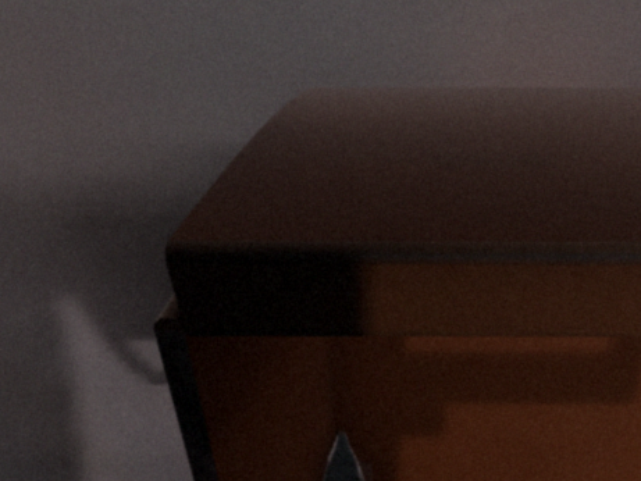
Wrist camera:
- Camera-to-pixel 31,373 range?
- Depth: 181 mm.
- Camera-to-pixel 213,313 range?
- Depth: 25 mm.
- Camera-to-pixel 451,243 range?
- Depth: 23 mm.
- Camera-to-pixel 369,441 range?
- Depth: 108 mm.
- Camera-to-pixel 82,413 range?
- Depth: 186 mm.
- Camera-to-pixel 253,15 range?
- Depth: 124 mm.
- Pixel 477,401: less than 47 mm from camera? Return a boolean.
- False
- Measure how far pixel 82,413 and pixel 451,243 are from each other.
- About 197 mm apart.
